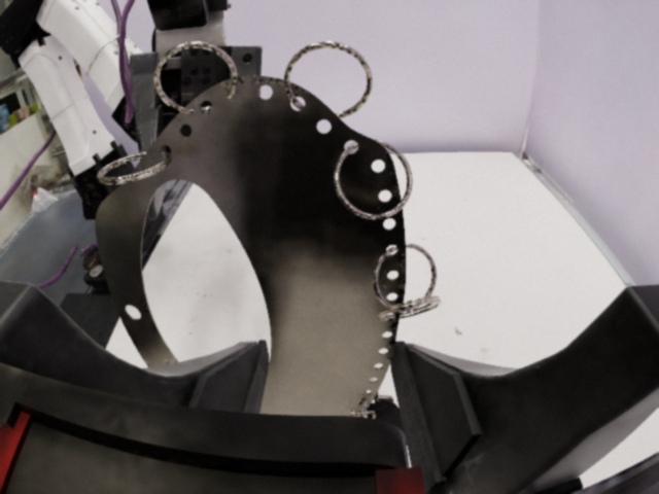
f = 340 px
- From where the camera stands, is the large silver keyring plate located at [285, 182] or pixel [47, 277] closer?
1) pixel [47, 277] 2) the large silver keyring plate located at [285, 182]
- 2
- What depth would a depth sensor at the camera report for pixel [28, 275]?
1) 40.0 inches 2) 18.3 inches
- 2
- Along the optical axis, what's the offset from pixel [489, 394] to pixel [506, 165]?
1) 15.3 inches 2) 10.5 inches 3) 22.4 inches
- 3
- How much more remote from the camera is pixel [57, 247] than pixel [293, 380]?
1) 15.1 inches 2) 66.1 inches 3) 24.7 inches 4) 40.4 inches
- 1
- Estimate the distance between the camera and pixel [235, 136].
1) 3.6 inches 2) 1.0 inches 3) 1.9 inches 4) 0.5 inches
- 1
